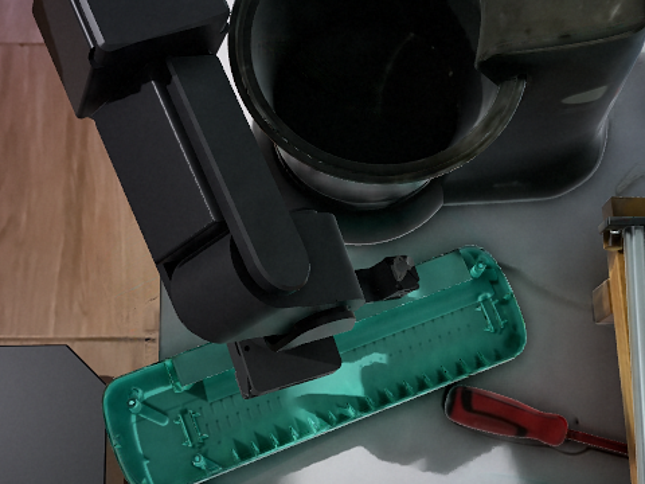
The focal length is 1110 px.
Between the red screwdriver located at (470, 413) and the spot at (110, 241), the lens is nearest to the red screwdriver located at (470, 413).
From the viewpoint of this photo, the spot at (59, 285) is 189.9 centimeters away.
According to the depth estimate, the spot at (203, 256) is 63.1 centimeters from the camera.
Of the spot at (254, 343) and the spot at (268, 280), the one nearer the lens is the spot at (268, 280).
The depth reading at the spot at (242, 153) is 63.2 centimeters.
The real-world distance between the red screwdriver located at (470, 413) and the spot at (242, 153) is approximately 32.9 centimeters.
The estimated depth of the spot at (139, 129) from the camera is 63.7 centimeters.
